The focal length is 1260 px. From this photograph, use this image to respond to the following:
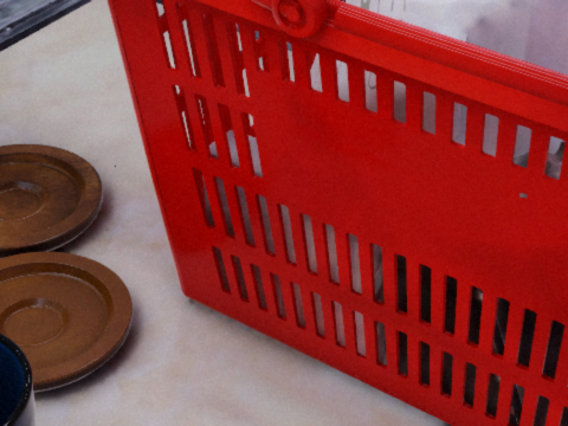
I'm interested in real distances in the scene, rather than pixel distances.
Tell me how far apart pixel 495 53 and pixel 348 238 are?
0.16 m

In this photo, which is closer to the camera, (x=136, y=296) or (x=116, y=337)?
(x=116, y=337)

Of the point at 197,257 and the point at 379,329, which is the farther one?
the point at 197,257

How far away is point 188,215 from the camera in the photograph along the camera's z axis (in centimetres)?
68.6

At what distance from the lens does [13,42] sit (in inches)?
39.43

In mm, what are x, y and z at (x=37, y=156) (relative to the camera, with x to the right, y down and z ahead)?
(-164, -37, 838)

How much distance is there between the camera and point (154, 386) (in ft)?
2.24

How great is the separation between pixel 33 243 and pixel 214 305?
0.12m

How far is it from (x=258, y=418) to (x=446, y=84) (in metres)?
0.24

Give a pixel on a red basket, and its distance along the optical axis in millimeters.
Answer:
(318,169), 598 millimeters

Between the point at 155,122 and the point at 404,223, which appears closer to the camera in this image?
the point at 404,223

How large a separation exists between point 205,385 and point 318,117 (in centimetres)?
18.4

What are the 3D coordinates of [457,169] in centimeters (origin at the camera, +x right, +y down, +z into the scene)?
(7.5, -1.9, 54.4)

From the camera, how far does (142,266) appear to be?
0.77 metres

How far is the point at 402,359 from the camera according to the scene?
0.66m

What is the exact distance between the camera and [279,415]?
66.7cm

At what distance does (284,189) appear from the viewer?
623 mm

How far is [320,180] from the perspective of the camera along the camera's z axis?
0.60 meters
